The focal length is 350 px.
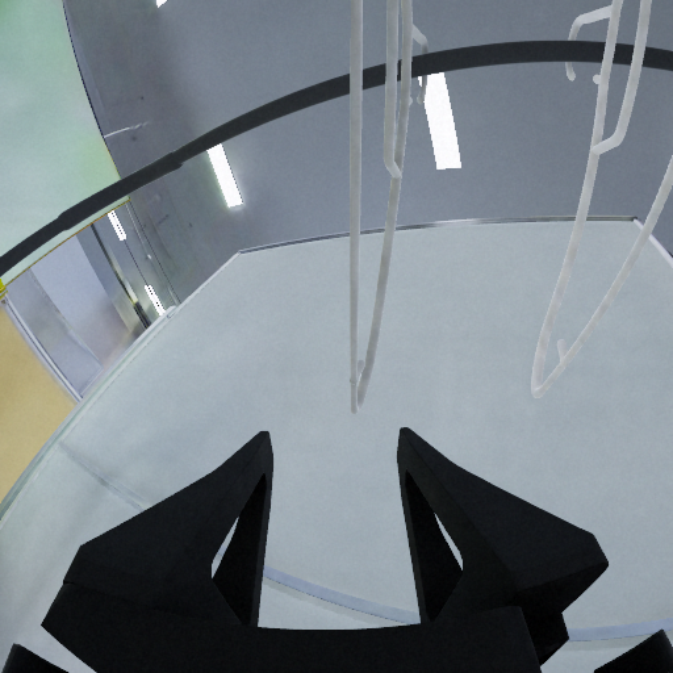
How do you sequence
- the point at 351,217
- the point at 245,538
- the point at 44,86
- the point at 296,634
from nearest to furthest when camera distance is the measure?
1. the point at 296,634
2. the point at 245,538
3. the point at 351,217
4. the point at 44,86

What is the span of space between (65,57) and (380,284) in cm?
170.9

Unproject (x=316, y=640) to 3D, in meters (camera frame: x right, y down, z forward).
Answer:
(-0.003, 0.037, 0.031)

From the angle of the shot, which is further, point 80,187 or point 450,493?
point 80,187

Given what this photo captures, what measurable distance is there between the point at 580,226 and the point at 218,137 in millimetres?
327

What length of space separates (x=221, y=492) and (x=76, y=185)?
1.508 meters

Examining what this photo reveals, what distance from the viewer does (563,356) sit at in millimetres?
147

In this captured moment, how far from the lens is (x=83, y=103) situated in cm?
95.4

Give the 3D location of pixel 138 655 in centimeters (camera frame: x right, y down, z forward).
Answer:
(-2.6, 4.2, 2.7)

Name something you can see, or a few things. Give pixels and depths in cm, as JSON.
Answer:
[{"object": "black clothes rack", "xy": [221, 133], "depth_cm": 29.7}, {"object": "white plastic hanger", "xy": [408, 34], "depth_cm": 14.2}]

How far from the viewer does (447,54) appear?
194 mm

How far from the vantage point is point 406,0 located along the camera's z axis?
12.5 cm

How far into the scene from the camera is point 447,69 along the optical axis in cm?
20.4

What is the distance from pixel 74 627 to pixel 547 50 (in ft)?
1.134

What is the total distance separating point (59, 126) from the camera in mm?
880

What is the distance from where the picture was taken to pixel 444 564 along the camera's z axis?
0.081 metres

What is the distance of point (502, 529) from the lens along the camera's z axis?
49 mm

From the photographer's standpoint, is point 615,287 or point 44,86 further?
point 44,86
